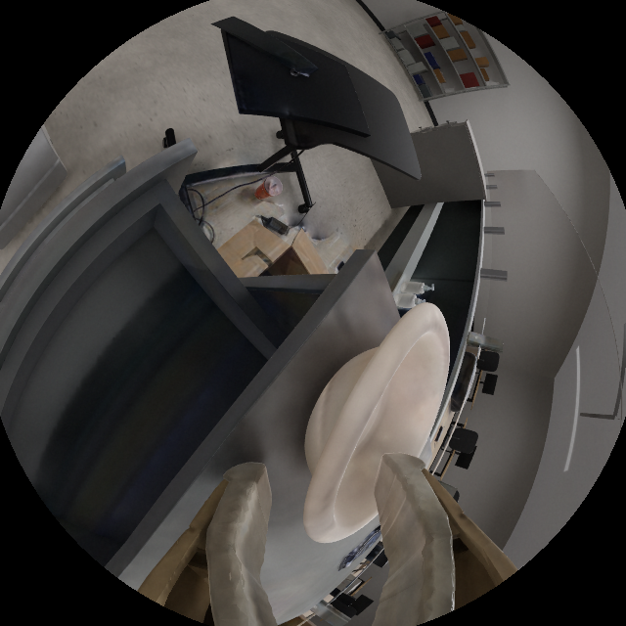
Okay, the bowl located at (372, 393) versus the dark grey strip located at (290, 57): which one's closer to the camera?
the bowl

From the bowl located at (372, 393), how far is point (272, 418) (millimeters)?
52 millimetres

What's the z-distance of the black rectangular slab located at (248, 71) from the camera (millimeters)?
209 millimetres

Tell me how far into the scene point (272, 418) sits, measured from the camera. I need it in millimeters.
95 millimetres

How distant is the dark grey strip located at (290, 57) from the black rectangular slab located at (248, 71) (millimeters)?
103 millimetres

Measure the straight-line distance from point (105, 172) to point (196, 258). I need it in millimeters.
314 millimetres

